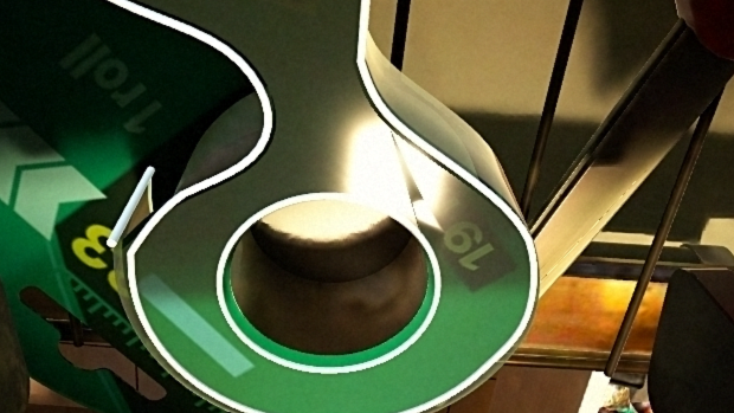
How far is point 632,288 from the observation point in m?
0.215

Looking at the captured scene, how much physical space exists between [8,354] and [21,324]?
0.155 ft

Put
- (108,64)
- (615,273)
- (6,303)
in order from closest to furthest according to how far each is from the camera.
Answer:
(6,303) < (108,64) < (615,273)

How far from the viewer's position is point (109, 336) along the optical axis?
12.8cm

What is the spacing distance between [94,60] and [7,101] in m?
0.016

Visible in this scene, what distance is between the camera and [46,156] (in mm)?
110

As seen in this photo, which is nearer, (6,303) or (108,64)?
(6,303)

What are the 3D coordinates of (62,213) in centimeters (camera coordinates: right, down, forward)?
(-5.3, 0.1, 11.5)

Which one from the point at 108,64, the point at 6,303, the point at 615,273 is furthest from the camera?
the point at 615,273

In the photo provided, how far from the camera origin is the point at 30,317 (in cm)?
12.5

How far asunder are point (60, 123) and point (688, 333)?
0.095m

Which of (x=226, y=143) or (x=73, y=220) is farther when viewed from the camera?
(x=73, y=220)

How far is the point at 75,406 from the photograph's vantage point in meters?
1.531

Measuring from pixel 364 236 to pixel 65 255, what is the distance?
53 mm

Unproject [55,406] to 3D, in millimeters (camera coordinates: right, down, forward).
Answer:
(-717, 460, 1531)

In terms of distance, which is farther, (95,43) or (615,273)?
(615,273)

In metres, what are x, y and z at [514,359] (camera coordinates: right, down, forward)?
(0.031, 0.032, 0.139)

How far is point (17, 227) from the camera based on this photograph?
4.55 inches

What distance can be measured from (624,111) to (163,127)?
0.243 ft

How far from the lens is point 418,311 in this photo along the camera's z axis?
10.3 cm

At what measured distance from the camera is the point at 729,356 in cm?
6.9

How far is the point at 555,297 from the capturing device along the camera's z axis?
0.216 metres

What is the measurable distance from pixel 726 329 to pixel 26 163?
104mm
